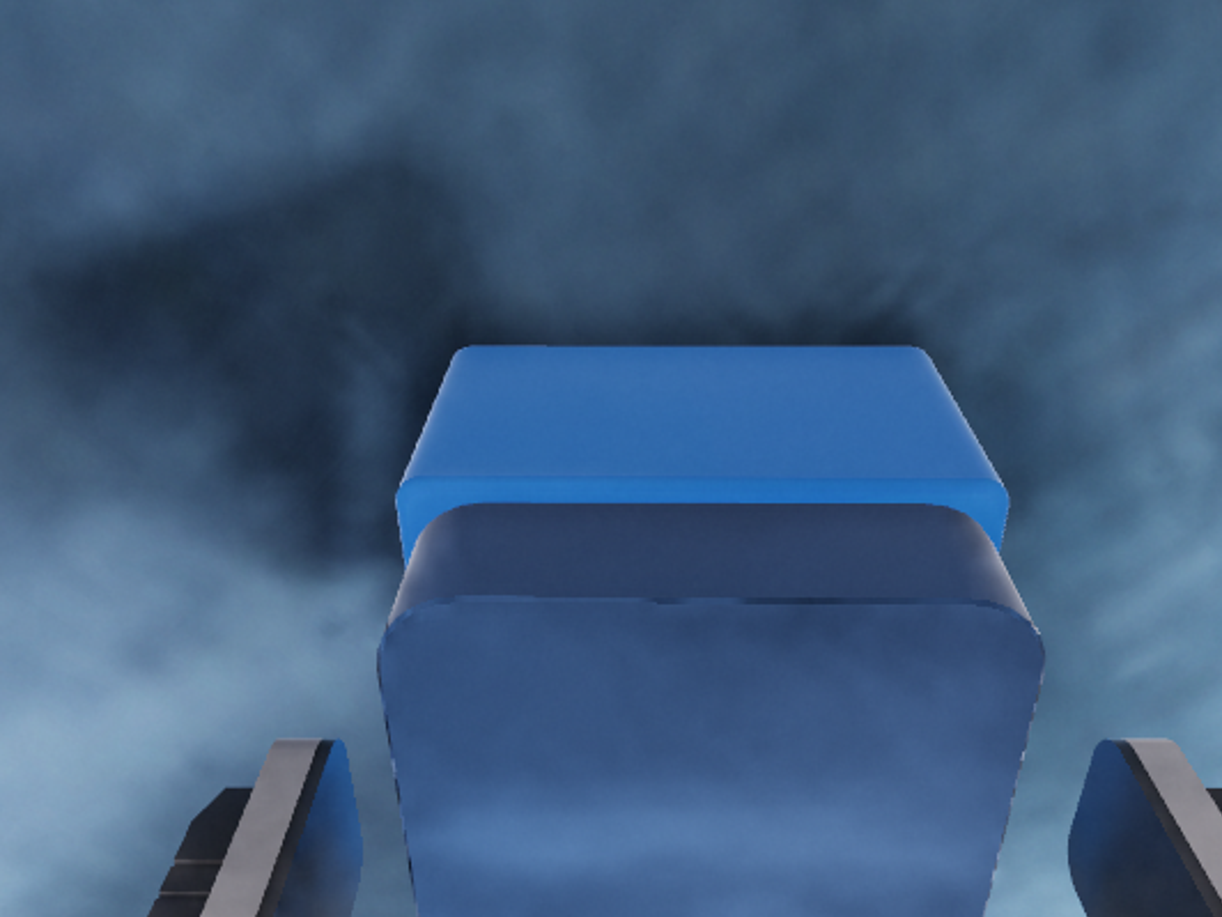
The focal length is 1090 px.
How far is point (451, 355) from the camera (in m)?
0.143
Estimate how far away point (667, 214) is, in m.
0.133
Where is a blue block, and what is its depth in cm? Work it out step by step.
Position in the image: (664, 660)
Opposite edges: (379, 689), (1040, 689)
Apparent size = 1040 - 379 = 661 px
Real size ~ 6.1 cm
Distance = focal length * real size / apparent size = 1090 * 6.1 / 661 = 10.1 cm
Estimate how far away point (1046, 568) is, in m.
0.159
